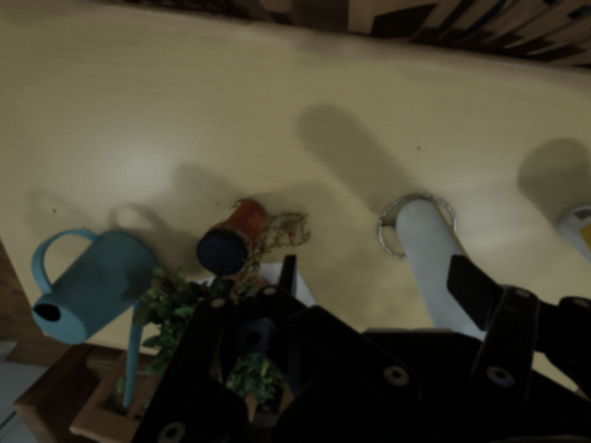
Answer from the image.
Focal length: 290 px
Prompt: What's the camera's distance to the jar at column 256, row 217 in inches? Digits only.
Response: 19.0

Prompt: How long is a straight line from the fingertips to the potted green plant at column 187, row 295 in inches? Digits only.
Response: 14.2

Prompt: From the tips of the fingers, how far forward along the approach axis is pixel column 216, row 267 in inches? Digits only.
Response: 9.2

Prompt: Identify whether the jar at column 256, row 217 is left or right of the gripper in the image.
Response: left

Prompt: sideways + vertical offset from gripper axis to pixel column 216, row 267
Use inches. Digits only. Use signs: + is left and down.
Response: 7.1, 4.9

Prompt: Still short of pixel column 438, row 52 after the jaws advance 20 inches straight ahead?
Response: Nope.

Prompt: Where does pixel column 438, row 52 sit laterally compared with the fingertips in inches? Digits only. Count left as positive.
Response: -5.4

Prompt: What's the remaining forward stroke to pixel column 244, row 241 in inches? Digits only.
Response: 9.5

